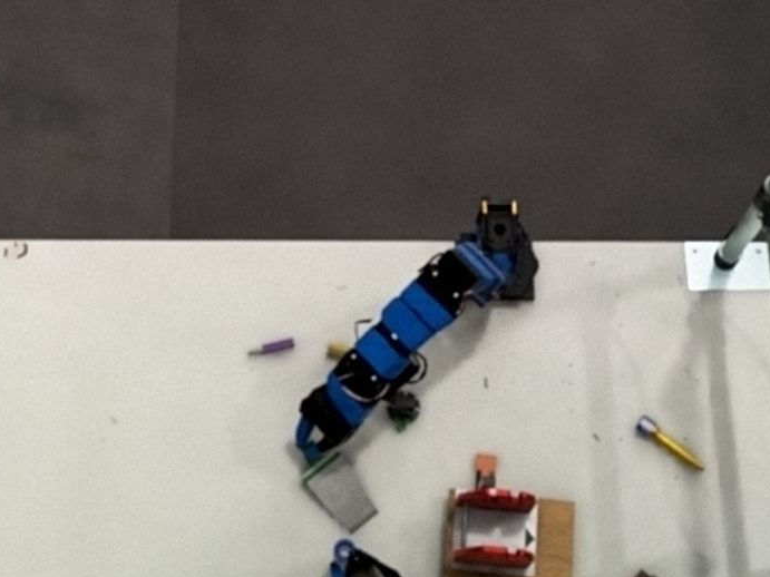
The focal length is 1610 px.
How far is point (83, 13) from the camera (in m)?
3.07
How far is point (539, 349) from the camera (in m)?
2.03
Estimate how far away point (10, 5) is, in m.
3.08
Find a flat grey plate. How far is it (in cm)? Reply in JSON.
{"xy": [340, 497], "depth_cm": 194.8}
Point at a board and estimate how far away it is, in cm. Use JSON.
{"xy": [557, 528], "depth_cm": 191.1}
